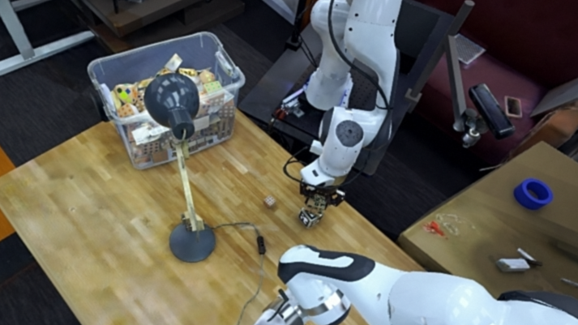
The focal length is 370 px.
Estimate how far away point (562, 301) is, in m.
0.458
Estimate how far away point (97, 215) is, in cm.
124.5
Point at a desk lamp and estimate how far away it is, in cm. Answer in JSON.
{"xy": [165, 104], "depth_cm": 95.3}
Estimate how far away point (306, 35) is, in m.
1.790
